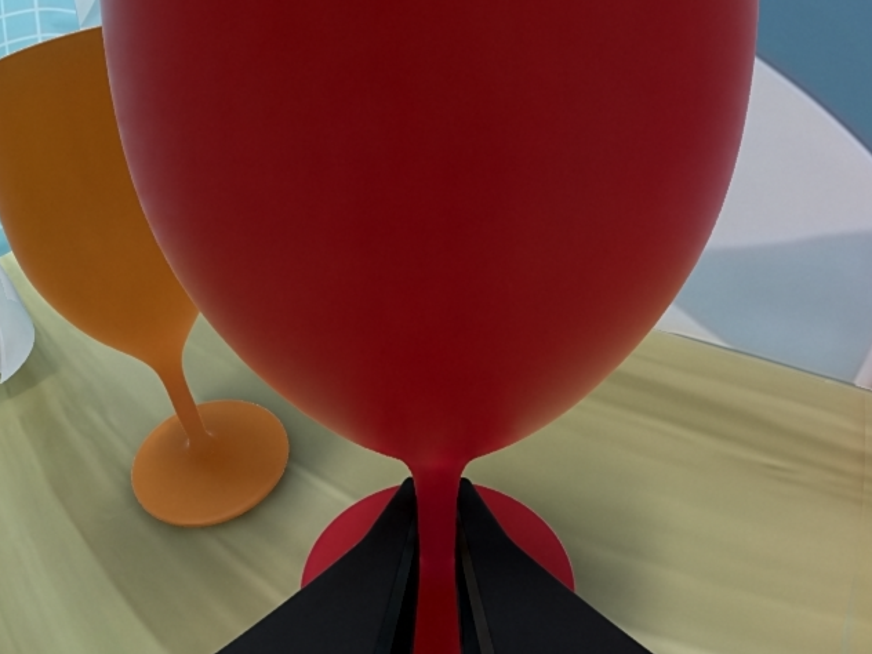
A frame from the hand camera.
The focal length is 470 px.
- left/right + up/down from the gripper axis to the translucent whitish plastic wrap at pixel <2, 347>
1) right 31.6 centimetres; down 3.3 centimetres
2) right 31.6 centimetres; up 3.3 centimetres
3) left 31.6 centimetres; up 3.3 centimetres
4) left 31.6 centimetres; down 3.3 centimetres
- 4
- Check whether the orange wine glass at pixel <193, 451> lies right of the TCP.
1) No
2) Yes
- 1
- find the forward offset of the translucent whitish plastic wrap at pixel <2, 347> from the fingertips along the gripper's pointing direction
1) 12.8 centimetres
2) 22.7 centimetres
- 1
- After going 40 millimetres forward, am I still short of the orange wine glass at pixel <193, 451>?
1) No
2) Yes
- 2
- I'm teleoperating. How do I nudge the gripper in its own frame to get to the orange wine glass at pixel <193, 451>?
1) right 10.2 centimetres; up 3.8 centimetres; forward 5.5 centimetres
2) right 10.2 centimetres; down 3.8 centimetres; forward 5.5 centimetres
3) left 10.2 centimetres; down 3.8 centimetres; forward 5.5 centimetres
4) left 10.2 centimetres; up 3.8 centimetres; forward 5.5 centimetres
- 3
